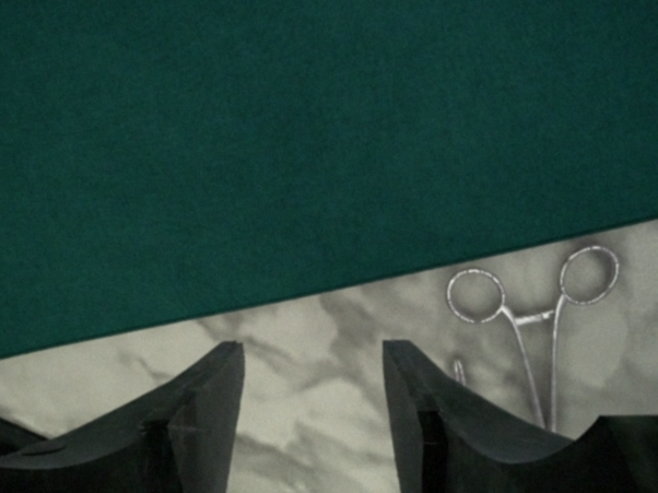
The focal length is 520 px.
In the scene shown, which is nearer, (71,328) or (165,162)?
(165,162)

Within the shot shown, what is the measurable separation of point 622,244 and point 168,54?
185mm

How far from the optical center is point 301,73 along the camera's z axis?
0.183 m

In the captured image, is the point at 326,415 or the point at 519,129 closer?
the point at 519,129

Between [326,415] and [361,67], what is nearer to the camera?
[361,67]

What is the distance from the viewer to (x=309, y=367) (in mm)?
228

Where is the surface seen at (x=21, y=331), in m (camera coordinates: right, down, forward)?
(-0.134, 0.037, 0.226)

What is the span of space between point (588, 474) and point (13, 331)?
24.6 cm

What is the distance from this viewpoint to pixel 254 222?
0.664 ft

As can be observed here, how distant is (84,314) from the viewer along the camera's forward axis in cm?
22.1

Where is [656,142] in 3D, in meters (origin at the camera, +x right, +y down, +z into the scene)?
(0.117, -0.037, 0.184)

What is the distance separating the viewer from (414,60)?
179mm

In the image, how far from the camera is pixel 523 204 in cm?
19.5

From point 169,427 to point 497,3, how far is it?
6.45 inches

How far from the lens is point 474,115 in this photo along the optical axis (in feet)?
0.607

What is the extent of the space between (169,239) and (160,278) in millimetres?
18

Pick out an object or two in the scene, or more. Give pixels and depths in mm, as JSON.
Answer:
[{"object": "silver clamp", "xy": [505, 310], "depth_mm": 208}]

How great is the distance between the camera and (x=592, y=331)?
0.215 meters
